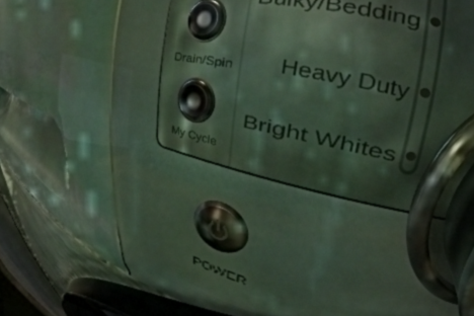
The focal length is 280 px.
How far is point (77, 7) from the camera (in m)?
0.077
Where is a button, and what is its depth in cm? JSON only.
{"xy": [208, 11], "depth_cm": 6.1}
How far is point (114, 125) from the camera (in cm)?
7.9
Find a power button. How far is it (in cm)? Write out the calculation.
Location: (233, 238)
Edge pixels: (199, 205), (242, 248)
Size in pixels = √((242 − 199)² + (248 − 205)²) = 61 px
Physical size ≈ 1.7 cm
Distance = focal length × physical size ÷ size in pixels = 280 × 1.7 ÷ 61 = 7.8 cm
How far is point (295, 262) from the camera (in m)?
0.069
